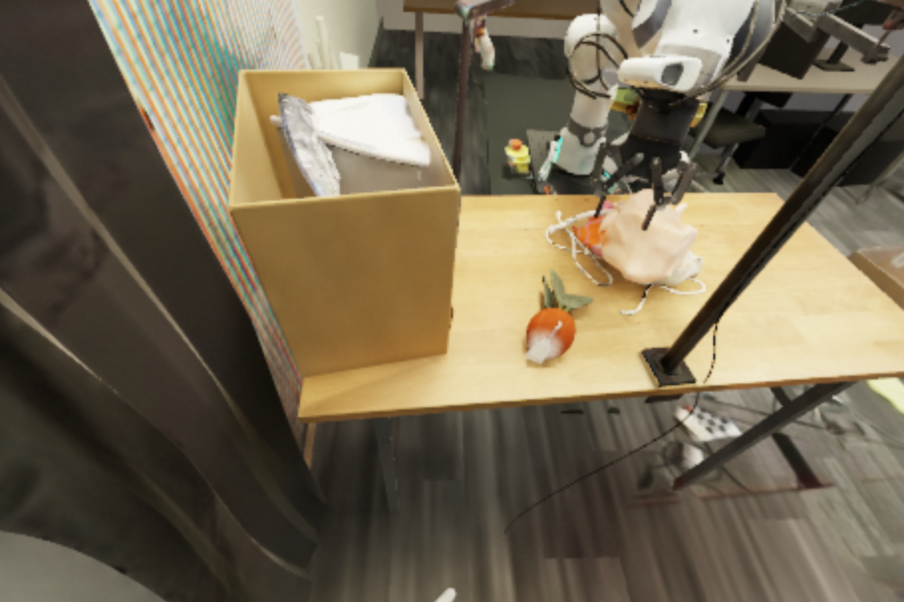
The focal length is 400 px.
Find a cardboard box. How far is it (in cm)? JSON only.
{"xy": [366, 304], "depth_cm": 55.5}
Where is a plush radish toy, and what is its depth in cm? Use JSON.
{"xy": [557, 328], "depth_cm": 63.5}
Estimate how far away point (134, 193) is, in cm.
48.1
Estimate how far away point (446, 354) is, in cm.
69.5
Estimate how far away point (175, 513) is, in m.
0.54
